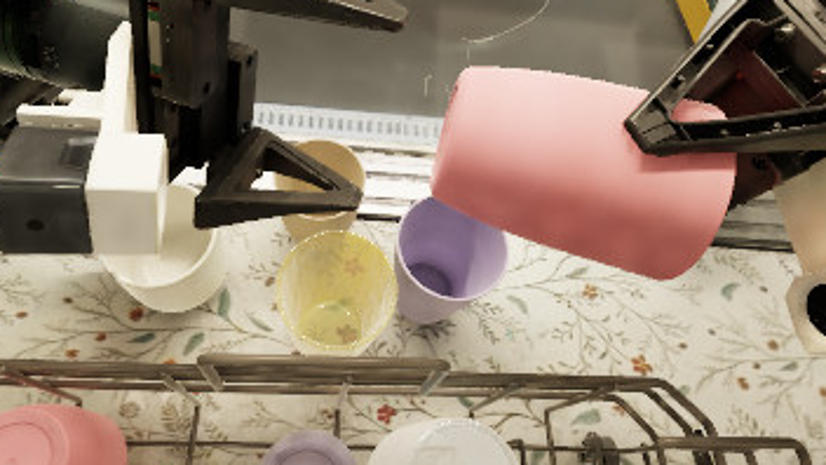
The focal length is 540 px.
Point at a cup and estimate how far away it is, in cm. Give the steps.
Pixel: (547, 149)
Opposite edges: (443, 122), (727, 209)
Span in the image = sqrt((727 - 443)**2 + (209 - 122)**2) = 297 px
True span ~ 10.7 cm
Distance = focal length * true span / span in the image = 540 * 10.7 / 297 = 19.5 cm
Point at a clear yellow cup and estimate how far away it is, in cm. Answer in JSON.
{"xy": [339, 268], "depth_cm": 44.4}
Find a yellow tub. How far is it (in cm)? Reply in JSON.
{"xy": [691, 5], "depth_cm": 74.5}
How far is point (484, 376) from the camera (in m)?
0.335
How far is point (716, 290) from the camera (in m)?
0.557
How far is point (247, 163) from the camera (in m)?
0.276
